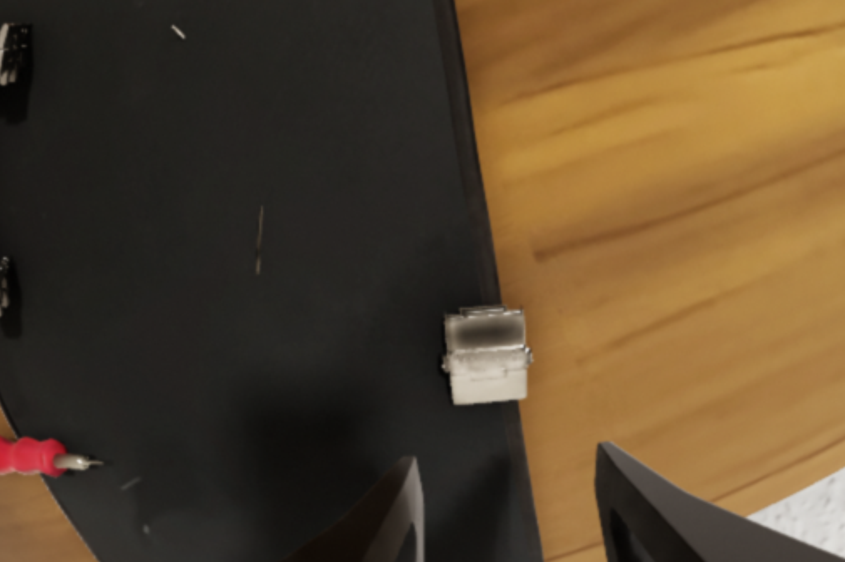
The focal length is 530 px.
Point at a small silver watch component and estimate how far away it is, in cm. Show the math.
Pixel: (482, 335)
Edges: (441, 358), (531, 350)
Span in the image = √((531 - 441)² + (358 - 350)²) = 90 px
True span ≈ 2.5 cm
Depth = focal length · true span / span in the image = 530 · 2.5 / 90 = 14.7 cm
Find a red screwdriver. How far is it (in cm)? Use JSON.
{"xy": [30, 462], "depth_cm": 14.9}
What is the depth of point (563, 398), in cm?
16.6
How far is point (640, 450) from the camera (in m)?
0.176
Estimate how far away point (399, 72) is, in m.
0.123
